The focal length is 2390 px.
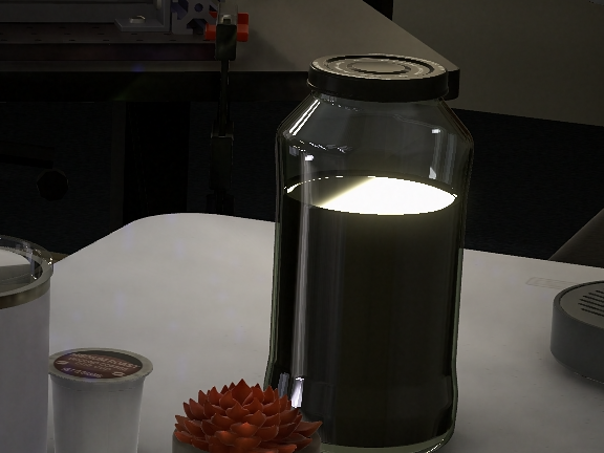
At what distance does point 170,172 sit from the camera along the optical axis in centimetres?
220.3

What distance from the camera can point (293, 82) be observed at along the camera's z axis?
68.49 inches

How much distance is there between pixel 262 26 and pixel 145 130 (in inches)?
12.08

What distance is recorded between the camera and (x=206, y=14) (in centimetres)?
179.2

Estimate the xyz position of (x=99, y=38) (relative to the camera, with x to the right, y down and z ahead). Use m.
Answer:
(-0.149, -0.139, 1.760)

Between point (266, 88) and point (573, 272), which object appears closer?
point (573, 272)

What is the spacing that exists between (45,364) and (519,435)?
0.818 ft

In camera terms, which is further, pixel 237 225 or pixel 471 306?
pixel 237 225

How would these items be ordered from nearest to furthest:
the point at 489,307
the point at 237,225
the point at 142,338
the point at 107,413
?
the point at 107,413 < the point at 142,338 < the point at 489,307 < the point at 237,225

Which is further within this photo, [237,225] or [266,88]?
[266,88]

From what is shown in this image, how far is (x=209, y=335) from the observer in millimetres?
1282

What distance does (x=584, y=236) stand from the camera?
2.46 m

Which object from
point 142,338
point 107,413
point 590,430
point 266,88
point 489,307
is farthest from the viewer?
point 266,88

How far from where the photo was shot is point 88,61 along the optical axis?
1.74 m

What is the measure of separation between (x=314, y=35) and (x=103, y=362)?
0.84 m

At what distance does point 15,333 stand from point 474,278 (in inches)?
18.28

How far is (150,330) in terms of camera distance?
128.4 cm

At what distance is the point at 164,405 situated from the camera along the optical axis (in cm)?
116.9

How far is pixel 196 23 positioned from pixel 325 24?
151mm

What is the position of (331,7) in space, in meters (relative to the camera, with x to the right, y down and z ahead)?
(0.025, -0.184, 2.012)

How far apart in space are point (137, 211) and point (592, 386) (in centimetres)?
102.7

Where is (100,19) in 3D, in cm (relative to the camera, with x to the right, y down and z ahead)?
(-15.3, -15.7, 181.1)

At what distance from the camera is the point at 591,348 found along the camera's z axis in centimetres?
122.5
